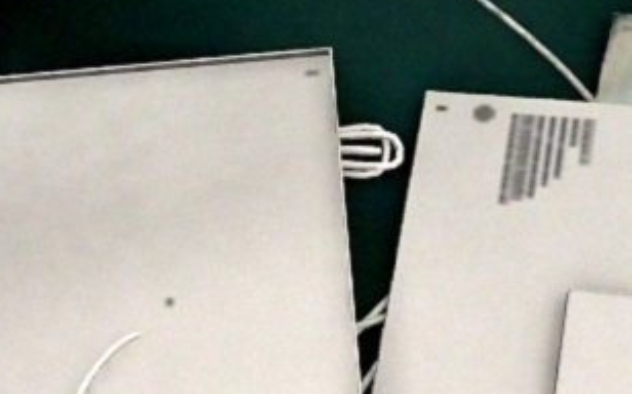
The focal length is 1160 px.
Prompt: At what distance from the camera does the point at (403,210) appear?
Response: 53.8cm

Prompt: At what distance from the camera does the point at (87,122) appear?
Response: 51.9cm

Prompt: At what distance from the camera does the point at (433,187) appear?
Response: 53.1cm

Prompt: At what distance from the camera does the point at (115,202) appear?
Response: 50.5cm

Prompt: At what distance from the camera does the point at (606,42) appear?
Response: 57.6cm

